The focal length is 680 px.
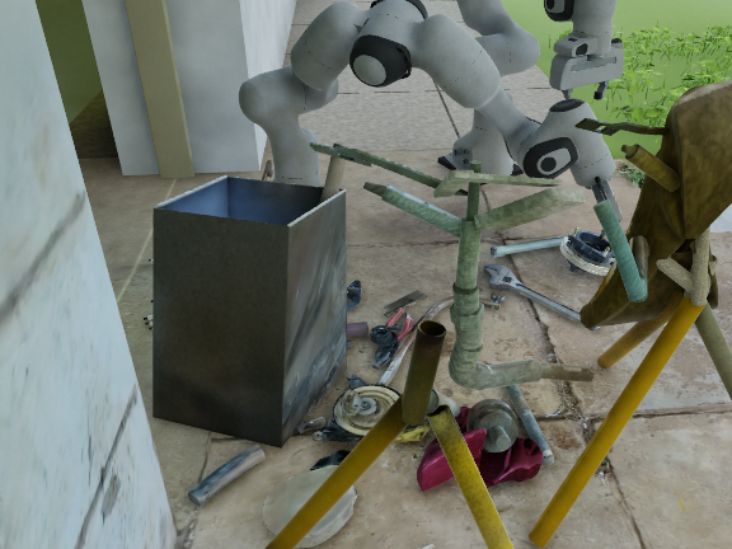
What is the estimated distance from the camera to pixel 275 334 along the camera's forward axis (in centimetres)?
102.2

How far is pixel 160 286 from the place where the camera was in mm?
1069

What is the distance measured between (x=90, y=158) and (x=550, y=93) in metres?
1.695

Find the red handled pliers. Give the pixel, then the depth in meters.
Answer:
[383,359], 1.270 meters

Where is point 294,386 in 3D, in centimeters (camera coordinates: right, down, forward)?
(-11.4, 18.0, 108.9)

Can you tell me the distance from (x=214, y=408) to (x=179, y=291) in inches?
8.10

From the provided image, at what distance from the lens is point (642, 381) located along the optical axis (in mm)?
872

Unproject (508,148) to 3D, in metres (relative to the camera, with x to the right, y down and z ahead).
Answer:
(0.315, -0.279, 1.476)

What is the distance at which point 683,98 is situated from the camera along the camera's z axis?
0.729 m

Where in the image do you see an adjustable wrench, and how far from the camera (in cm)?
(506, 284), 146.0 cm

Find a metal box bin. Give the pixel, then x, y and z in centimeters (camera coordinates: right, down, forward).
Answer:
[277, 299], at (-12.9, 3.6, 99.7)

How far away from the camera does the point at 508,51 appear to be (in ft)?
5.797

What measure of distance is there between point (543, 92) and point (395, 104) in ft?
1.987

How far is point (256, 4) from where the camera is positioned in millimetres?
2147

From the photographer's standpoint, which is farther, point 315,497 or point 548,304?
point 548,304

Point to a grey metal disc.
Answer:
[489, 416]

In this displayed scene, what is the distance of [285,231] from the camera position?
950mm

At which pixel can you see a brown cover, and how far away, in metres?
(727,134), 0.708 metres

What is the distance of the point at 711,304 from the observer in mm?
896

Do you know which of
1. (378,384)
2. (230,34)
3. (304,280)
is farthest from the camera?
(230,34)

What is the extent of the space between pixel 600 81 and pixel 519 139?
307 millimetres

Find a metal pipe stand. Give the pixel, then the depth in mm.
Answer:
(469, 332), 667 mm
